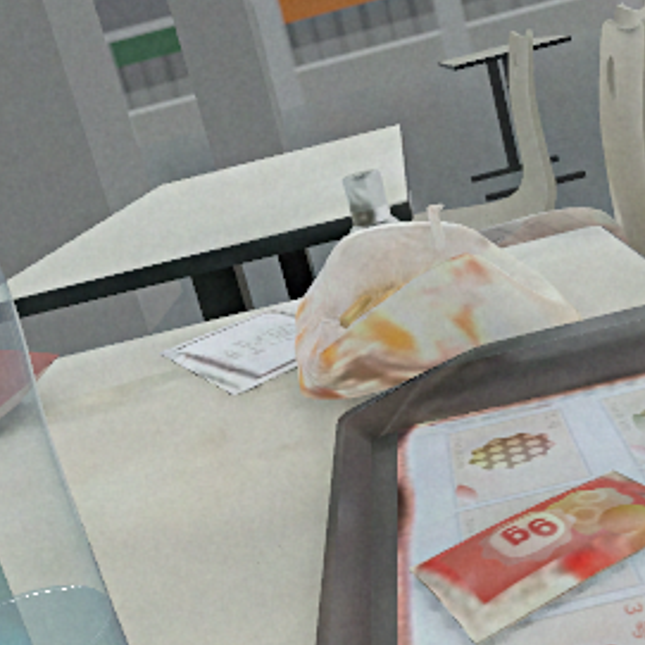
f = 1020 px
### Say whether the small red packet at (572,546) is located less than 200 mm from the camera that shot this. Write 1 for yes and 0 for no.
0

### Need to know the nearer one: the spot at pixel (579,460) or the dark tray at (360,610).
Looks like the dark tray at (360,610).

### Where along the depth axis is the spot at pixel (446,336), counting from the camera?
About 535 mm.

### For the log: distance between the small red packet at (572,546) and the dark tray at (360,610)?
I get 72 mm.

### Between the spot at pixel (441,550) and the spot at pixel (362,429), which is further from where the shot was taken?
The more distant is the spot at pixel (362,429).

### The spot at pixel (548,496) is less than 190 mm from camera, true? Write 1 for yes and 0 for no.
0

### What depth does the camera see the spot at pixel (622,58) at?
Estimated at 1502 mm.

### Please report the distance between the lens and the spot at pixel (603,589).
Roughly 307 mm.

